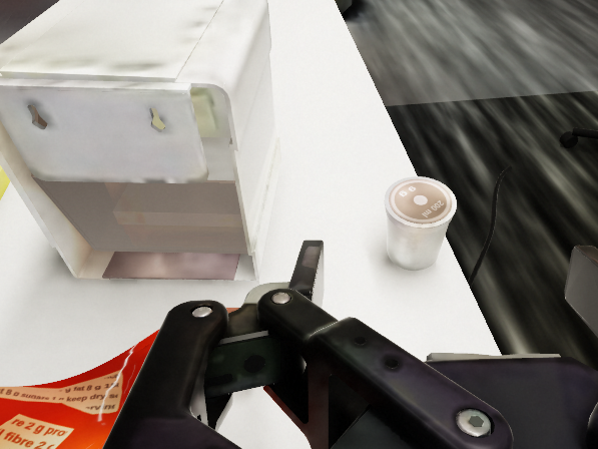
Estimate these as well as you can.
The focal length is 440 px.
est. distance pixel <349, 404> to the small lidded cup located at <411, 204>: 182 mm
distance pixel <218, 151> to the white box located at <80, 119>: 120 mm
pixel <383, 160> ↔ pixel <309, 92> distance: 132 mm
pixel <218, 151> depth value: 316 mm
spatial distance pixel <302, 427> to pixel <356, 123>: 339 mm
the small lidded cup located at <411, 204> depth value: 263 mm
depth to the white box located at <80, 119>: 203 mm
